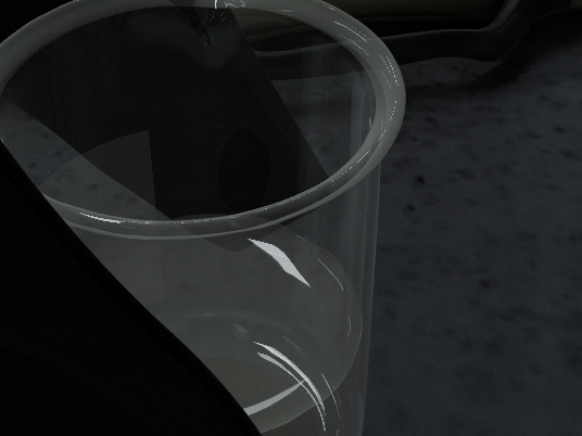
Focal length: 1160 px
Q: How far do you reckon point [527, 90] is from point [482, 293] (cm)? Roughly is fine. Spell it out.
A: Seven centimetres.
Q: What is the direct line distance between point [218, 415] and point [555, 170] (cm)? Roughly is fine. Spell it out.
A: Fifteen centimetres.
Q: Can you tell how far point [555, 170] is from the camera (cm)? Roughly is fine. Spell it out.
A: Twenty-six centimetres.
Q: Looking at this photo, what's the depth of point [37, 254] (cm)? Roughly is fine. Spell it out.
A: Eleven centimetres.
